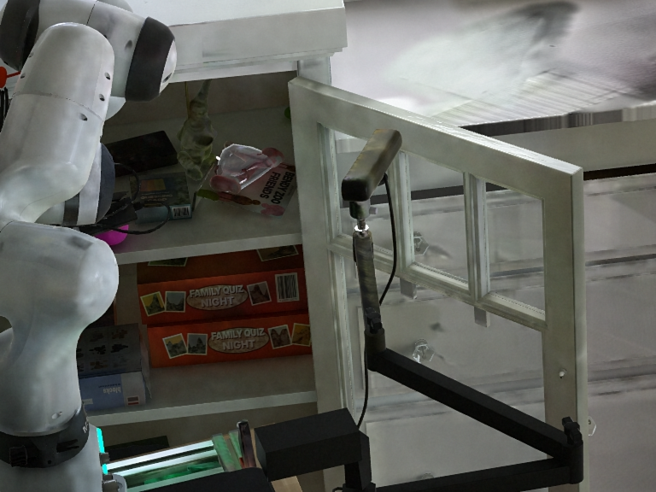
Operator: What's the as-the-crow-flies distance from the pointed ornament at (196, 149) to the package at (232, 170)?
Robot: 0.10 m.
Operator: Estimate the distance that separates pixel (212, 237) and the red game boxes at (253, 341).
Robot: 0.27 m.
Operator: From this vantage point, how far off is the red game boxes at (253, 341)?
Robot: 3.79 m.
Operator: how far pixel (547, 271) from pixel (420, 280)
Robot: 0.24 m.
